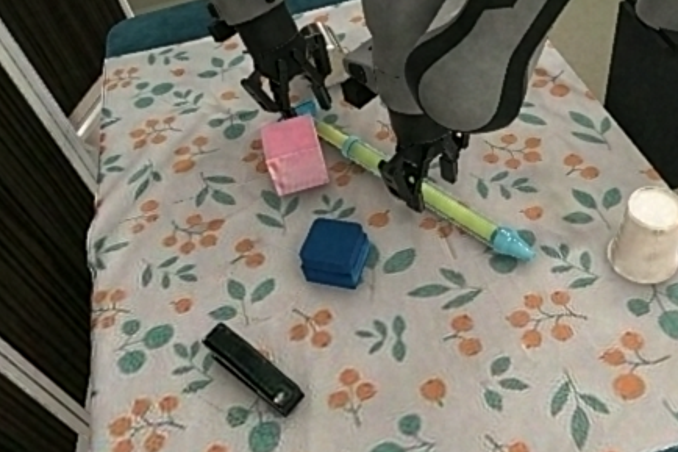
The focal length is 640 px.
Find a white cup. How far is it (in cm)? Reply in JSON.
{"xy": [656, 215], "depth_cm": 65.8}
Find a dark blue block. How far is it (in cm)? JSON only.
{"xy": [330, 238], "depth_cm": 74.5}
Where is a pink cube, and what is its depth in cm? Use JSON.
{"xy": [299, 141], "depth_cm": 83.4}
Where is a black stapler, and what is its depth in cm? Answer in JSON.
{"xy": [247, 371], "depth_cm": 65.8}
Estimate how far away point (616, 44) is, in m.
1.107
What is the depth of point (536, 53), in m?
0.524
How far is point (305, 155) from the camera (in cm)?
82.8
